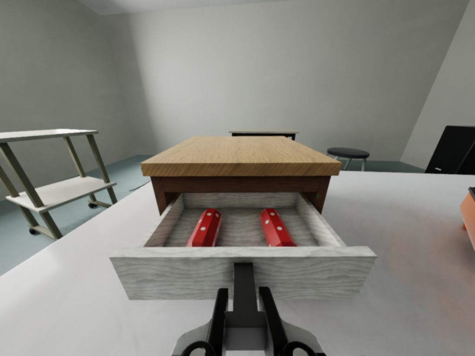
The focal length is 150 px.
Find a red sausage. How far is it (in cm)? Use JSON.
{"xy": [279, 233], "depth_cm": 13.3}
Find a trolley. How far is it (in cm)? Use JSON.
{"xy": [75, 186], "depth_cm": 125.8}
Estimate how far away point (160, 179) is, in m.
0.159
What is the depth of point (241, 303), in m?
0.073
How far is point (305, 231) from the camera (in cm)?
16.6
